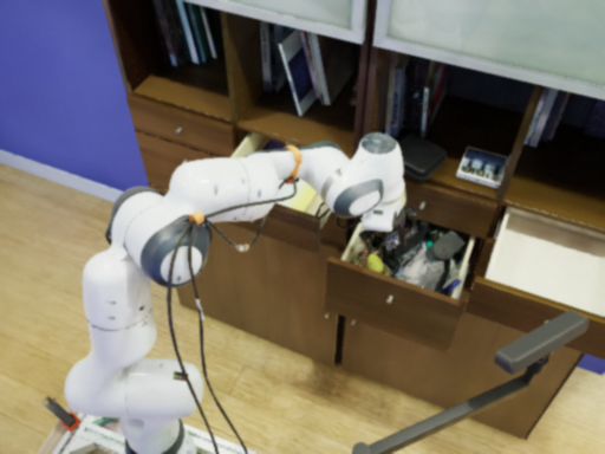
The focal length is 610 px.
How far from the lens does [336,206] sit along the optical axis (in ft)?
3.828

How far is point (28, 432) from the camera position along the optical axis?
7.235ft

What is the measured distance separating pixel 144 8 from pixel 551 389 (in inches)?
65.29

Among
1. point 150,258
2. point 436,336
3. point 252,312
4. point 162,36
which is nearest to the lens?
point 150,258

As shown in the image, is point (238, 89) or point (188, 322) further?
point (188, 322)

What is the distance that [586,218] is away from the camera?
4.672 ft

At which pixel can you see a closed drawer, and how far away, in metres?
(188, 131), 1.743 metres

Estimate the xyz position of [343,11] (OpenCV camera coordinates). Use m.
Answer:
(0.085, -0.452, 1.268)

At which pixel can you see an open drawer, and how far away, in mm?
(357, 300), 1586 mm

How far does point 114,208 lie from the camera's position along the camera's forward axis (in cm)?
102.4

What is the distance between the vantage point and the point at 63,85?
2497 millimetres

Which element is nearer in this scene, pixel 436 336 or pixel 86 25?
pixel 436 336

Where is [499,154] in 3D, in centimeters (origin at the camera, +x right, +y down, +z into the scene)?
(51.1, -18.9, 157.2)

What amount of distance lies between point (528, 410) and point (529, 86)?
107.6 cm

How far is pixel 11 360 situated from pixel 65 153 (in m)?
0.985

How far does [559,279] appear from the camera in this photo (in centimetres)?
145.8

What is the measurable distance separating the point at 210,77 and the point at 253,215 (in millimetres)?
887

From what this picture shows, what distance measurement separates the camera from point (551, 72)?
3.860 ft

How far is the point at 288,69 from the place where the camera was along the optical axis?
1.583 meters

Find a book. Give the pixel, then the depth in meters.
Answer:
[300, 82], 1.641 meters
